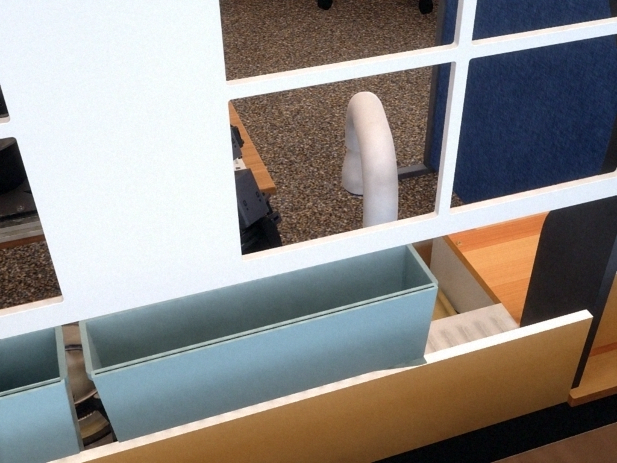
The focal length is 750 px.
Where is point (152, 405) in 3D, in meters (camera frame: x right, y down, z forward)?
(-0.105, 0.116, 0.500)

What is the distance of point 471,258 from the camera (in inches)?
31.76

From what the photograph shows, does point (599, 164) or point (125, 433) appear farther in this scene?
point (599, 164)

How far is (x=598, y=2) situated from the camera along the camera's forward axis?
115.0 cm

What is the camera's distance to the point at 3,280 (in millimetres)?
1585

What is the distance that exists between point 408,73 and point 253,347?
6.361 ft

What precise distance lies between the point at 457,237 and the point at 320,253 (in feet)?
1.326

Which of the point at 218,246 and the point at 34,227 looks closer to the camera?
the point at 218,246

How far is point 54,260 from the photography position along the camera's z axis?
40.3 cm

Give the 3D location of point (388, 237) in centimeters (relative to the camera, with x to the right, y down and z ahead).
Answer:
(5.1, 0.4, 47.6)

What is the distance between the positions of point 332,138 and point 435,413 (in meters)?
1.471

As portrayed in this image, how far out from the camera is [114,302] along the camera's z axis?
17.09 inches

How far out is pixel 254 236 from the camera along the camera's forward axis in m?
0.649

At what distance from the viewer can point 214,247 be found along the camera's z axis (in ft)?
1.424

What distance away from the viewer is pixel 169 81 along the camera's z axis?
0.364 m

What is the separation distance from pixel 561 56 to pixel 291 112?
996 mm

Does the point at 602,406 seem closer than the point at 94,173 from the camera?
No
